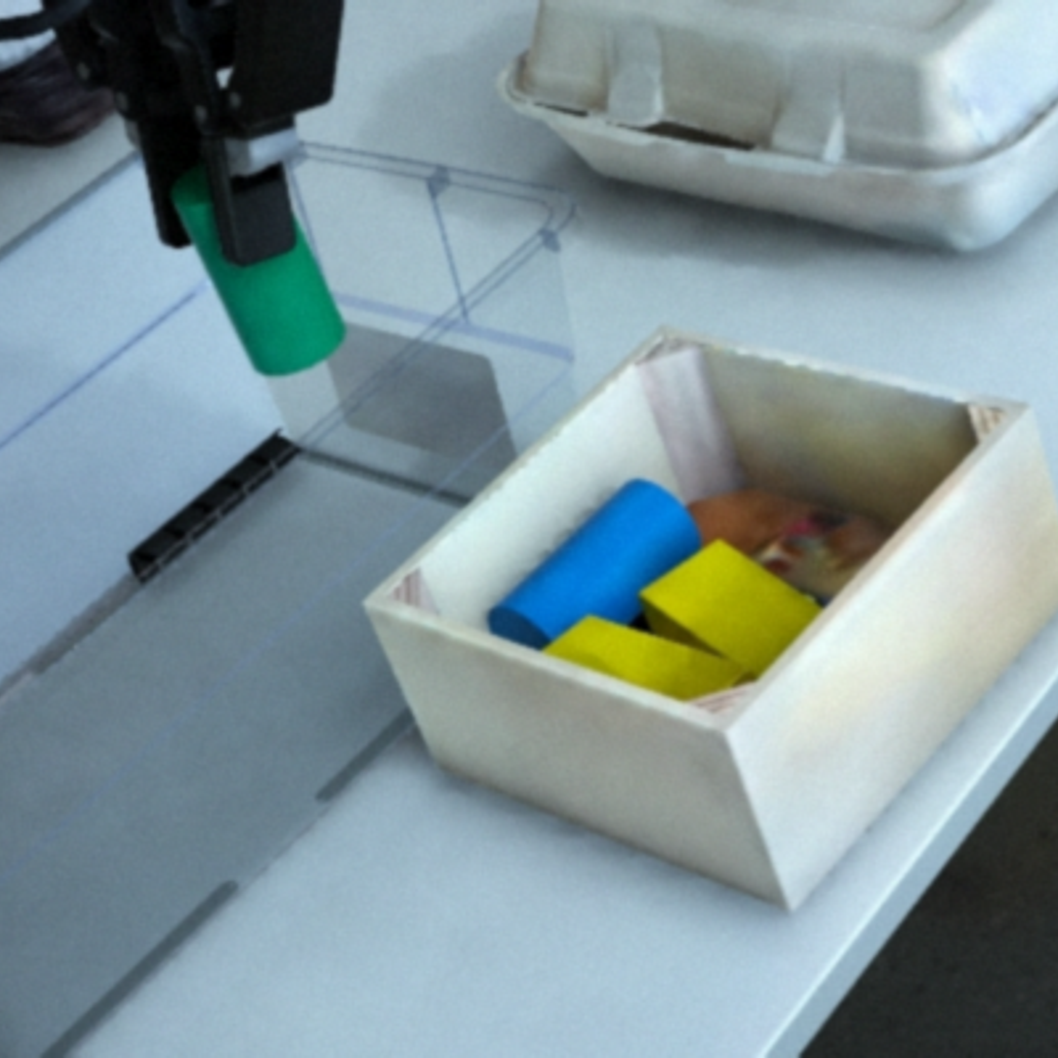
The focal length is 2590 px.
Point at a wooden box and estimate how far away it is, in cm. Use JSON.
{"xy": [702, 424], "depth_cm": 76.2}
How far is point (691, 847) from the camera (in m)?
0.66
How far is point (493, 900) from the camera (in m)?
0.68
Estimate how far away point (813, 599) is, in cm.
72.3
